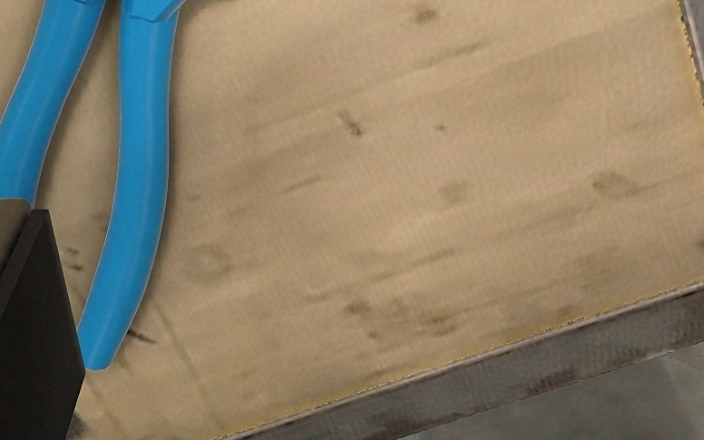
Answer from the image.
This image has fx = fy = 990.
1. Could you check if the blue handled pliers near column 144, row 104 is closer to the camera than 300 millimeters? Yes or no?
yes
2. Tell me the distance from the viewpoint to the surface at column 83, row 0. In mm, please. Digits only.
231
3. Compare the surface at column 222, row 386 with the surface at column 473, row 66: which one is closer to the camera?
surface at column 473, row 66
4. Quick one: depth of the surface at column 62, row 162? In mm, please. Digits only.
269
